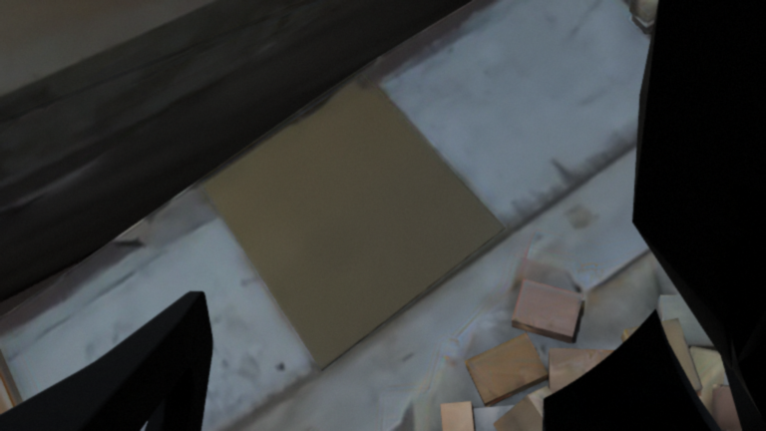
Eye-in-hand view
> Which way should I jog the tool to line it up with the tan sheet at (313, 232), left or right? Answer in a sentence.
It's left for the tan sheet at (313, 232).
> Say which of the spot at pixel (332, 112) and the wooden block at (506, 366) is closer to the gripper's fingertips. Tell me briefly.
The nearer one: the wooden block at (506, 366).
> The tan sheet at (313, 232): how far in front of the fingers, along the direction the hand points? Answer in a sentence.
That'd be 22.9 cm.
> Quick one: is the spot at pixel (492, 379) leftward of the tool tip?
nope
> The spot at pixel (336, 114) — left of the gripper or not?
yep
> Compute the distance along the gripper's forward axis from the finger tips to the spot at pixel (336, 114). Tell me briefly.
29.1 cm more.
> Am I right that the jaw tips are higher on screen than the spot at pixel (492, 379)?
Yep.
